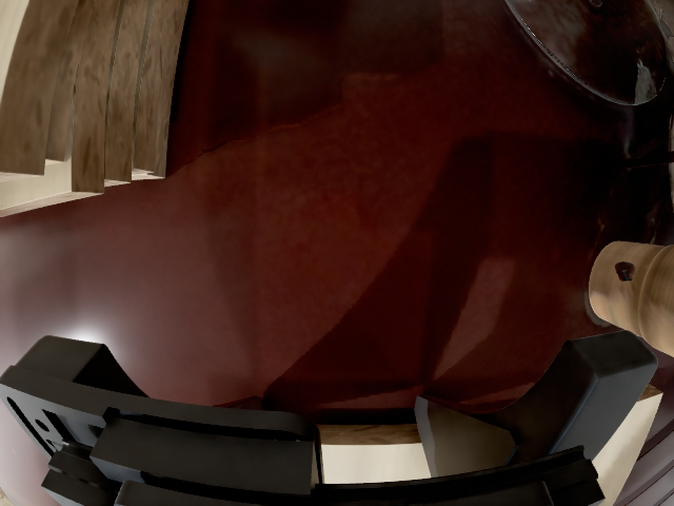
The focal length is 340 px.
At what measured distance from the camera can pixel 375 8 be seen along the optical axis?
0.434 feet

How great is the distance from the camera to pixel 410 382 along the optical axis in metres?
0.152

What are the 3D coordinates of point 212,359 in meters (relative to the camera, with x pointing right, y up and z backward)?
(-0.060, -0.052, -0.152)

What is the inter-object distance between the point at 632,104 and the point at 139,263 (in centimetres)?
28.4

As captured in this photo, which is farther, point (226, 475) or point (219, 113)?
point (219, 113)

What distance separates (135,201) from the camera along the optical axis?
0.144 meters

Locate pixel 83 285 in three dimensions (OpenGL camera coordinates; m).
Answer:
(-0.138, -0.017, -0.149)

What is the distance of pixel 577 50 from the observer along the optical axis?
5.04 inches

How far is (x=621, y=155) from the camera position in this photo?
0.450 feet

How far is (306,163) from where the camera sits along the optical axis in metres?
0.141

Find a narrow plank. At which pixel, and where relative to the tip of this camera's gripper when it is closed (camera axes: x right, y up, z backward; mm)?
(141,154), offset (-76, 110, 38)

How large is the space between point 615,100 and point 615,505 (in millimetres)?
323

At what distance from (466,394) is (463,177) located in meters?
0.105

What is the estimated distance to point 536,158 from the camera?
139 millimetres

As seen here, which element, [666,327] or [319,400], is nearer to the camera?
[666,327]

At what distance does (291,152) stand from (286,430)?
0.404 feet

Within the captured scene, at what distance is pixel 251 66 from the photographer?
136mm
